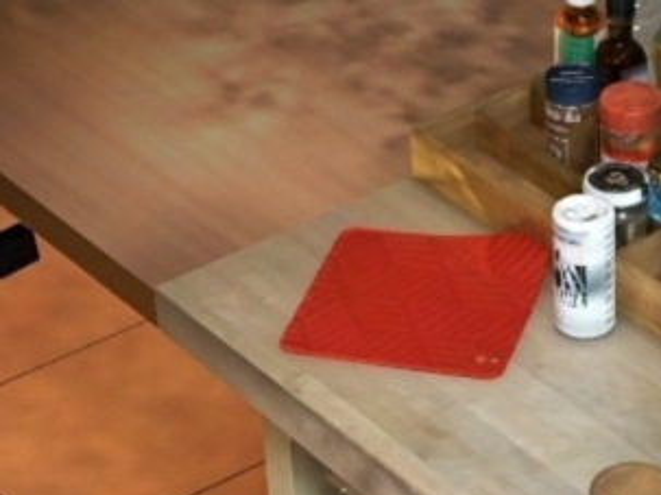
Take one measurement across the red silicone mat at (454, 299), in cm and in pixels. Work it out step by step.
Real size ~ 18.6 cm
Opposite edges: (314, 280), (532, 310)
Apparent size = sqrt((532 - 314)**2 + (310 - 280)**2) = 220 px
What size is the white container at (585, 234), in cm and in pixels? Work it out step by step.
Real size ~ 11.8 cm
Opposite edges: (583, 194), (583, 339)
Apparent size = 339 - 194 = 145 px
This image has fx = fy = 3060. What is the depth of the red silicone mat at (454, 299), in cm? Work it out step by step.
Distance = focal length * real size / apparent size = 3060 * 18.6 / 220 = 258.7 cm
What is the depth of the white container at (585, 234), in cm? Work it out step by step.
Distance = focal length * real size / apparent size = 3060 * 11.8 / 145 = 249.0 cm
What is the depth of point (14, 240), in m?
2.19
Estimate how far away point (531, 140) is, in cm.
270.9
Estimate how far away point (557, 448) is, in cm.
235.4
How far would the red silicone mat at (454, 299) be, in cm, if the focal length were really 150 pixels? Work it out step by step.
Distance = focal length * real size / apparent size = 150 * 18.6 / 220 = 12.7 cm
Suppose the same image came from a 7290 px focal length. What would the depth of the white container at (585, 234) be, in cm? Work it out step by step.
Distance = focal length * real size / apparent size = 7290 * 11.8 / 145 = 593.3 cm
